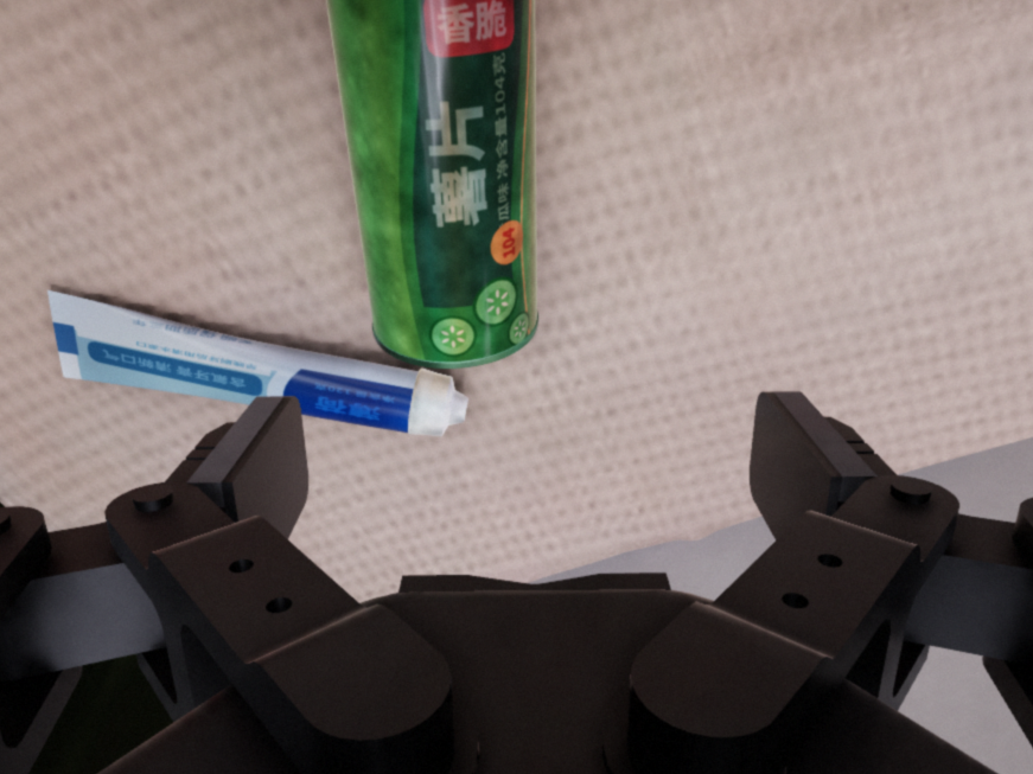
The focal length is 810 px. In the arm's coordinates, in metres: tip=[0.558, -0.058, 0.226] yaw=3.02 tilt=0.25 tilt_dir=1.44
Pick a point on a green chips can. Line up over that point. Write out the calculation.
Green chips can: at (474, 119)
Going straight down, the gripper lands at: (523, 165)
Gap right in the image ≈ -0.016 m
Gap up in the image ≈ 0.020 m
Image right, in the arm's axes = (cos(yaw), sin(yaw)) = (cos(3.02), sin(3.02)) = (-0.993, 0.121)
Image up, in the arm's axes = (-sin(yaw), cos(yaw)) = (-0.121, -0.993)
Move = gap right · image right + gap up · image up = -0.016 · (-0.993, 0.121) + 0.020 · (-0.121, -0.993) = (0.013, -0.022) m
New position = tip + move = (0.558, -0.058) + (0.013, -0.022) = (0.571, -0.080) m
Distance to move = √(0.013² + (-0.022)²) = 0.026 m
Lined up before the move (within 0.02 m)? 0.026 ≥ 0.02, so no
